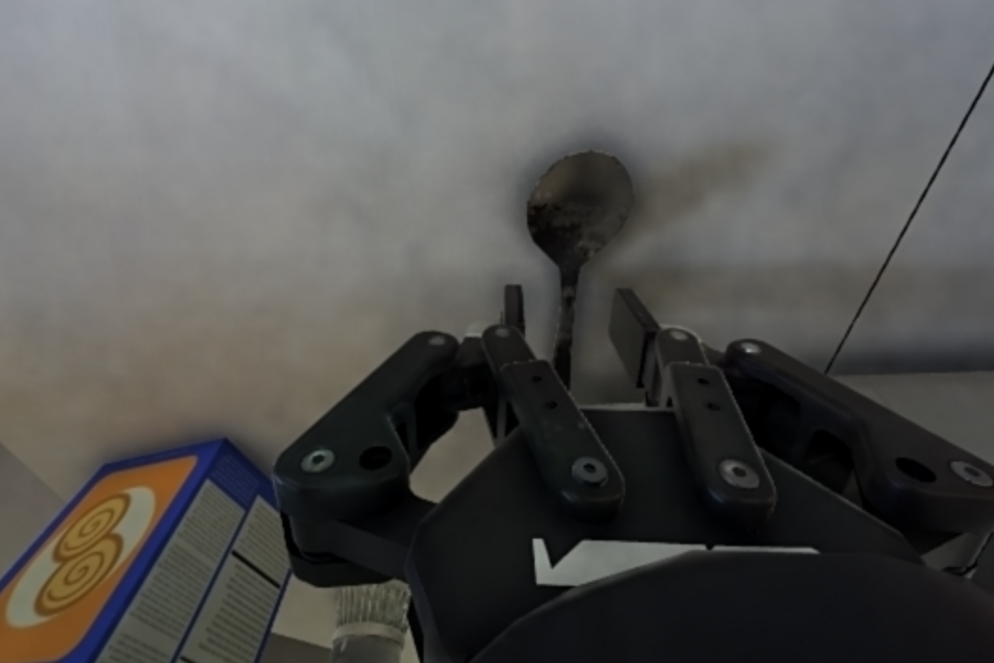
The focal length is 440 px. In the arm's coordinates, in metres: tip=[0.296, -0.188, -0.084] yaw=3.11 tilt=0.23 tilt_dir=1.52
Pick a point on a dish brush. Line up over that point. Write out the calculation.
Dish brush: pixel (364, 652)
Spot straight below the gripper: (561, 300)
Offset right in the image ≈ -0.118 m
Offset up in the image ≈ -0.304 m
Image right, in the arm's axes = (cos(yaw), sin(yaw)) = (cos(3.11), sin(3.11)) = (-1.000, 0.032)
Image up, in the arm's axes = (-sin(yaw), cos(yaw)) = (-0.032, -1.000)
Move = offset right * image right + offset up * image up = -0.118 * (-1.000, 0.032) + (-0.304) * (-0.032, -1.000) = (0.128, 0.300) m
Target = tip + move = (0.296, -0.188) + (0.128, 0.300) = (0.424, 0.112) m
Length of the move = sqrt(0.128^2 + 0.300^2) = 0.326 m
Lined up before moving (within 0.02 m)? 0.326 >= 0.02, so no
